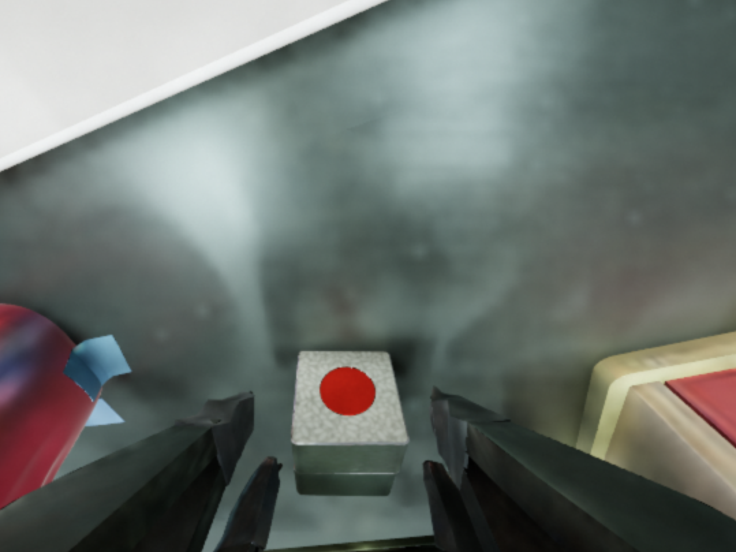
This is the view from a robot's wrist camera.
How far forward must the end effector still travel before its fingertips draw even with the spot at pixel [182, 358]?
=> ~0.015 metres.
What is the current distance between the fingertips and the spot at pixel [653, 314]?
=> ~0.121 metres.
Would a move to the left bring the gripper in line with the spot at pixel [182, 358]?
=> Yes.
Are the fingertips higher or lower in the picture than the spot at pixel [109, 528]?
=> Higher.
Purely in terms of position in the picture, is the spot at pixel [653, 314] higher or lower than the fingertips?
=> Higher.
